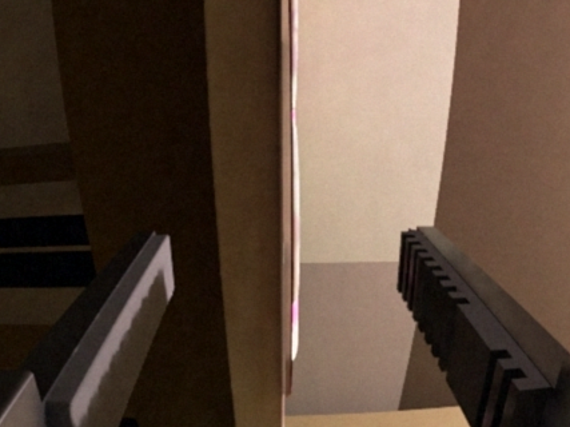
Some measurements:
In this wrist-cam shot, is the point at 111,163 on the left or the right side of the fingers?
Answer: left
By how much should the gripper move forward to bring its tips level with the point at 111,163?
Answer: 16.4 cm
